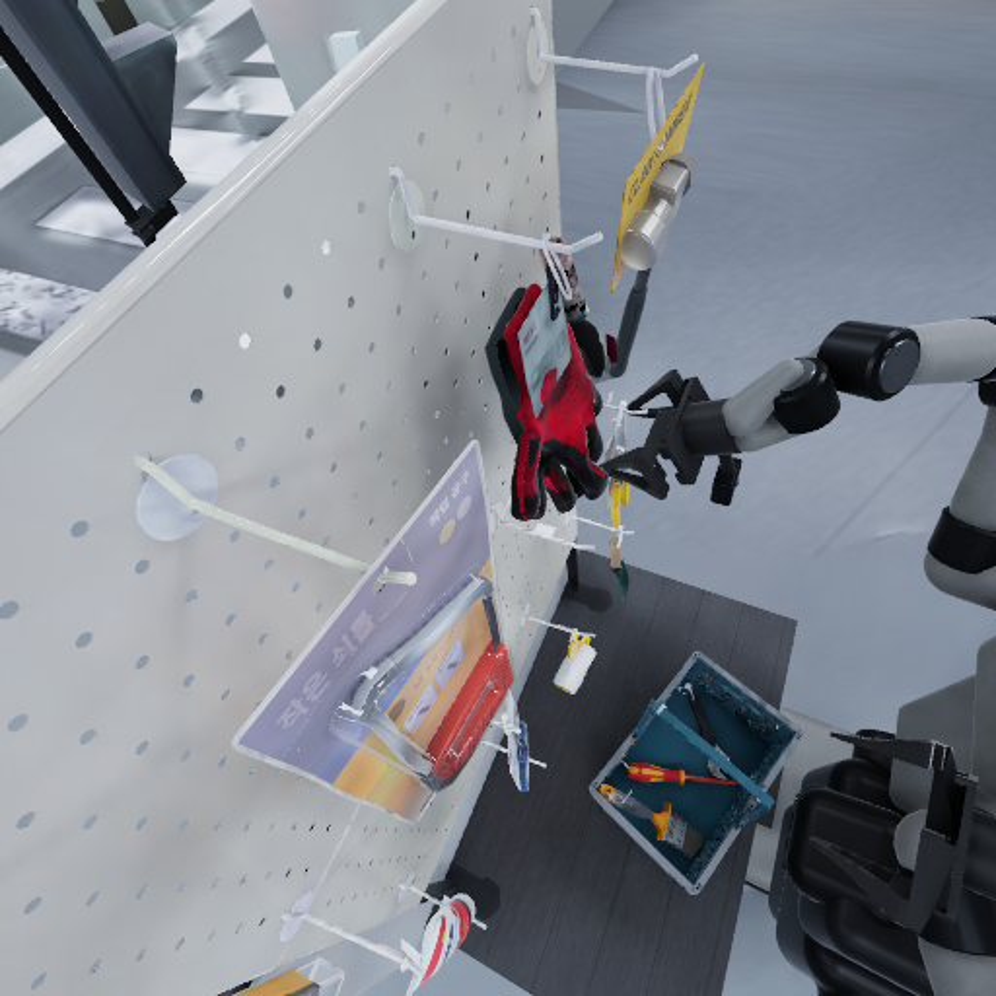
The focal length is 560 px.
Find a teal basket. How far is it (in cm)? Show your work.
Location: (707, 810)
Endpoints: (636, 841), (760, 697)
Span in the image = sqrt((760 - 636)^2 + (841 - 697)^2) = 190 px
Physical span: about 30.2 cm
Distance from the camera = focal length * physical span / span in the image = 560 * 30.2 / 190 = 89.0 cm
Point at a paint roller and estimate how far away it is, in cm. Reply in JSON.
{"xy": [578, 650], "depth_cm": 90.2}
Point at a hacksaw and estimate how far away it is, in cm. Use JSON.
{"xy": [327, 724], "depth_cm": 19.8}
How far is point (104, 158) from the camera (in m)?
1.41
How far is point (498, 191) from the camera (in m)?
0.36
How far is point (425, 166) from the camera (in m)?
0.28
